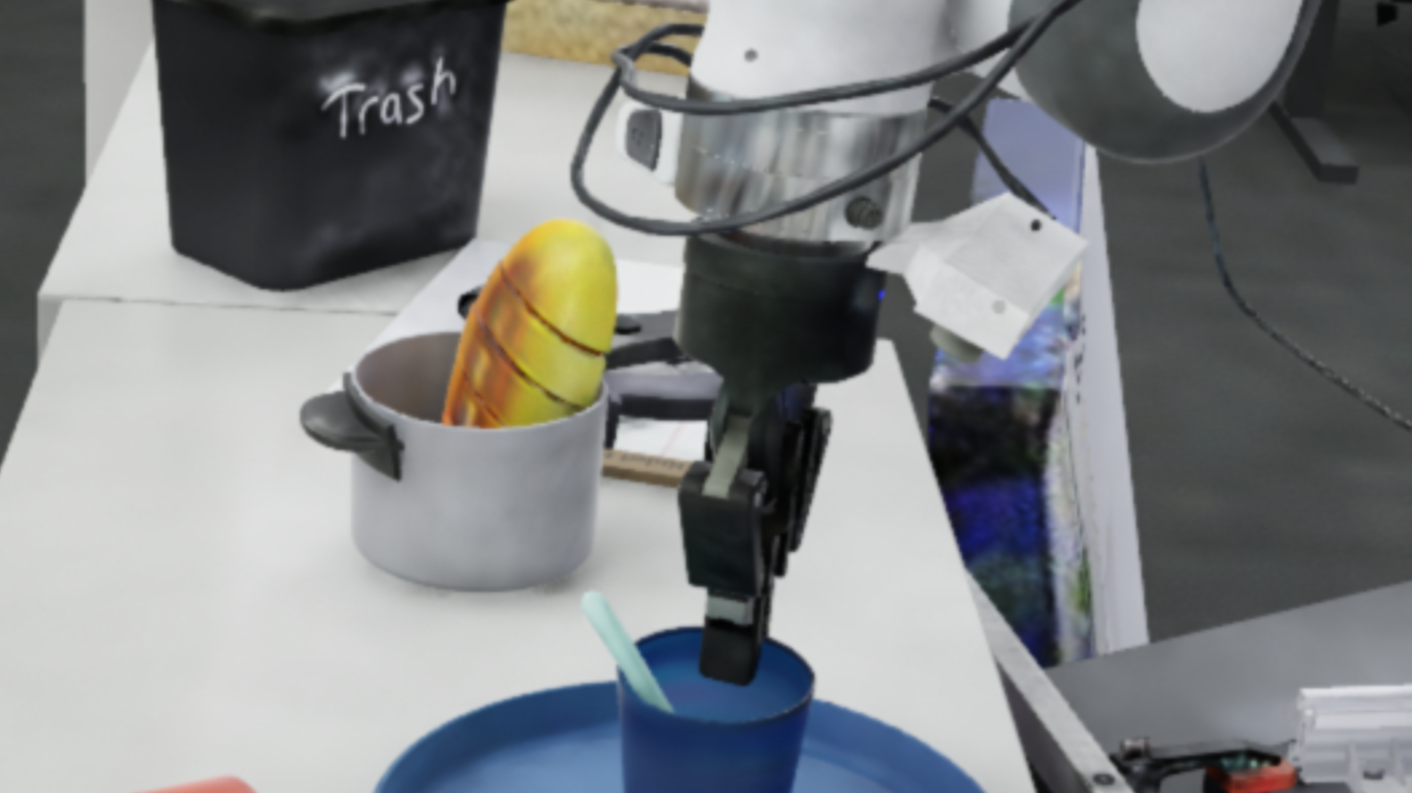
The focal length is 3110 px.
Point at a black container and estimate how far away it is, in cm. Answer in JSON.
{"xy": [338, 154], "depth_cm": 174.2}
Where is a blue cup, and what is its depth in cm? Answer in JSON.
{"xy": [724, 772], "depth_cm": 114.5}
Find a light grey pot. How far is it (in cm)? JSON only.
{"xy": [411, 529], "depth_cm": 140.6}
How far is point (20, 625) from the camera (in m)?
1.354
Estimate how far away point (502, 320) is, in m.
1.433
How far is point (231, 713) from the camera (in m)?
1.297
